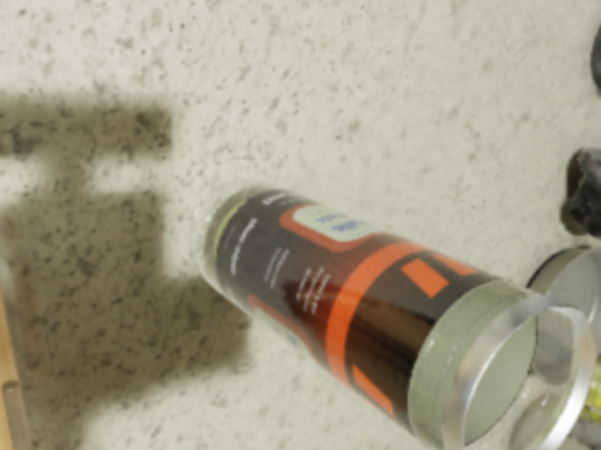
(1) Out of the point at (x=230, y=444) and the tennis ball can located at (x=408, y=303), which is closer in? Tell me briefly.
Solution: The tennis ball can located at (x=408, y=303).
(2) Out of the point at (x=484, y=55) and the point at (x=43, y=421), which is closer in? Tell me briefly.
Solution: The point at (x=43, y=421).
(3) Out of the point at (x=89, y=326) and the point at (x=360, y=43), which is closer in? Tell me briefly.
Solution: The point at (x=89, y=326).
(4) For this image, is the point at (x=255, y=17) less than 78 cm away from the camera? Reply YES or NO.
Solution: YES
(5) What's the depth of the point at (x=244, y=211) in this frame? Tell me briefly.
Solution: Roughly 36 cm.
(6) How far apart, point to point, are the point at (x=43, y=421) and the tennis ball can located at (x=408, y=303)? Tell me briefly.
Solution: Around 24 cm, point to point.
